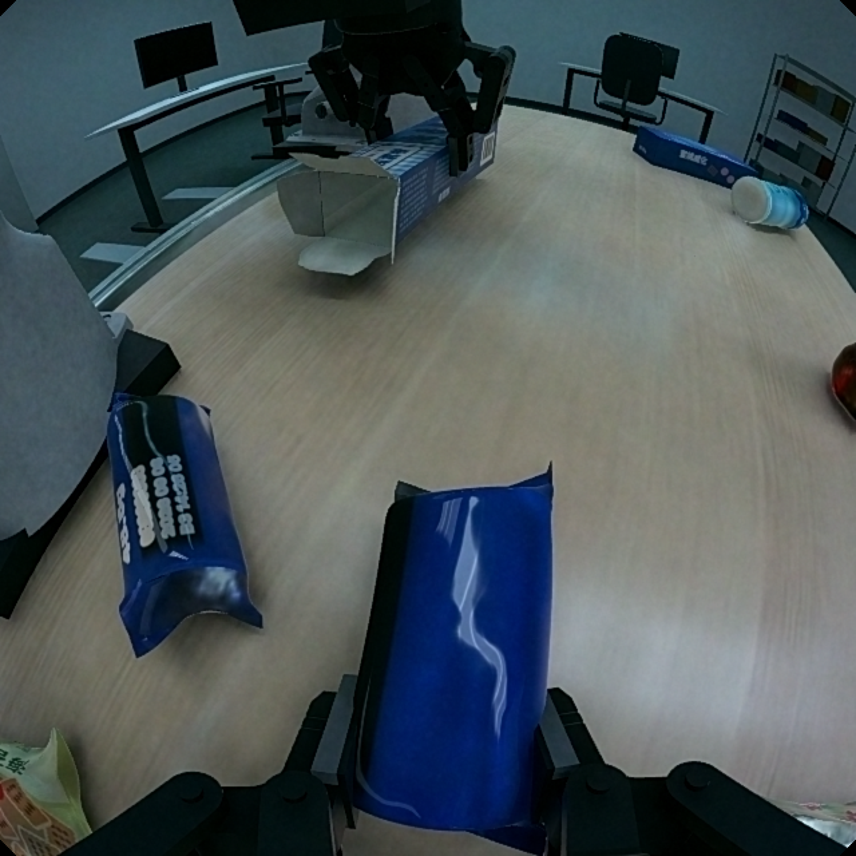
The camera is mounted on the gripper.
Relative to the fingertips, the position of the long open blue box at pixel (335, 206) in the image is higher.
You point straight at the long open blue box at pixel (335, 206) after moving 65 millimetres to the left and 212 millimetres up.
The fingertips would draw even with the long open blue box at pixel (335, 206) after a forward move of 161 millimetres.
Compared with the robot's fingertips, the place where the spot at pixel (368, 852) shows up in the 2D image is lower.
